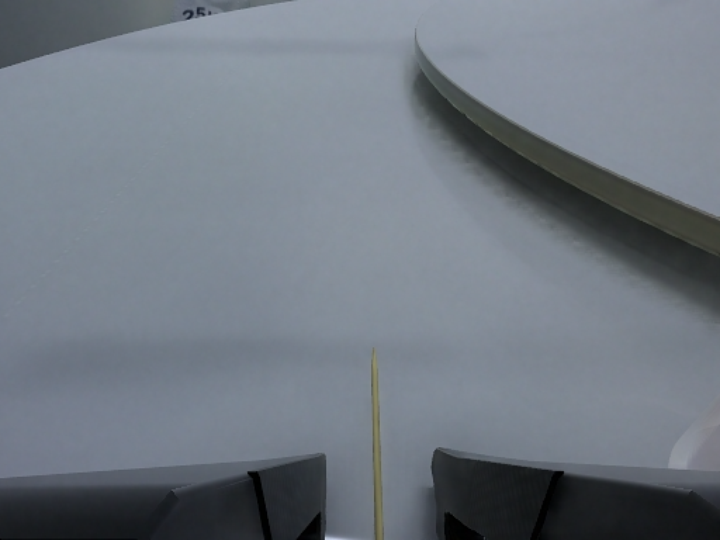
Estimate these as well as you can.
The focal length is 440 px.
* **depth of the toothpick @ x=376, y=376:** 12.1 cm
* **farthest of the point at x=197, y=23 and the point at x=350, y=331:** The point at x=197, y=23
* **further back: the point at x=312, y=464 or the point at x=125, y=62:** The point at x=125, y=62
* **estimated 3D distance, the toothpick @ x=376, y=376 to the point at x=312, y=464:** 5.1 cm
* **farther object (the point at x=487, y=207 | the point at x=288, y=338):** The point at x=487, y=207
* **real distance the point at x=350, y=331 to the point at x=288, y=338:** 1.9 cm
* **the point at x=242, y=284 camera range:** 15.3 cm
